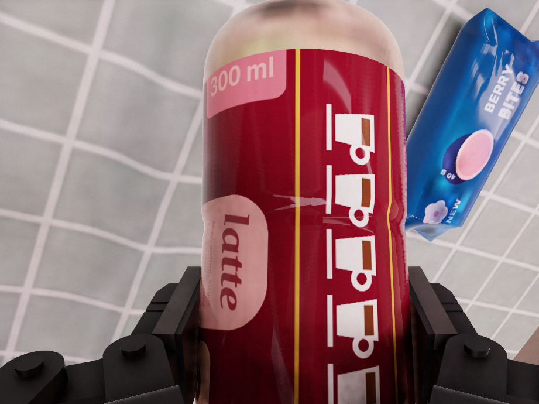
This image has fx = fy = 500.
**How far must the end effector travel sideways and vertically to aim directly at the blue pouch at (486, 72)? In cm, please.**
8.1 right, 5.6 up

